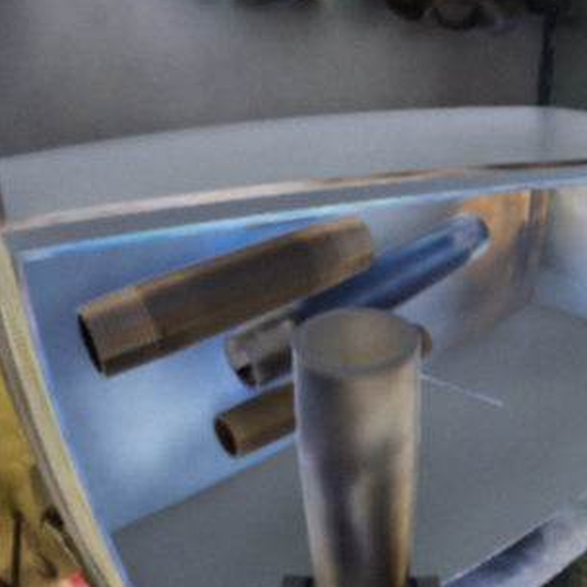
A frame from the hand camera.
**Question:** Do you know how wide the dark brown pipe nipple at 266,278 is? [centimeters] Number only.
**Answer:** 2.2

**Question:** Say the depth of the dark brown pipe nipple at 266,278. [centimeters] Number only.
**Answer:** 15.4

